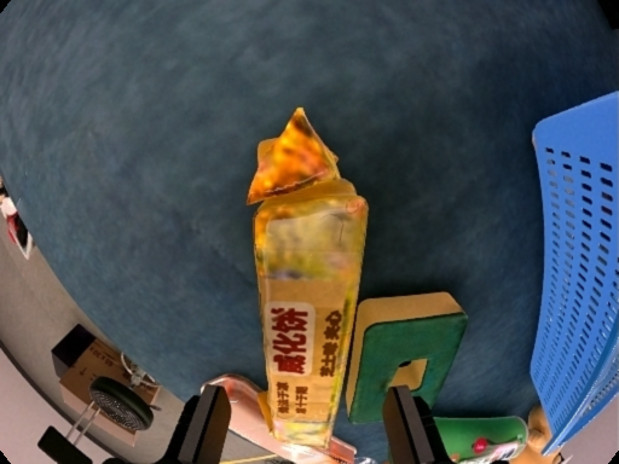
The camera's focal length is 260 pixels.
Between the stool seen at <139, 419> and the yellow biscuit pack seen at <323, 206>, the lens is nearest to the yellow biscuit pack.
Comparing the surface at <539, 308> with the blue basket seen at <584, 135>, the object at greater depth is the surface at <539, 308>.
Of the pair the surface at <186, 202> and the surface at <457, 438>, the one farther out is the surface at <457, 438>.
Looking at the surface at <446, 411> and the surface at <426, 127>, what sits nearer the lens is the surface at <426, 127>.
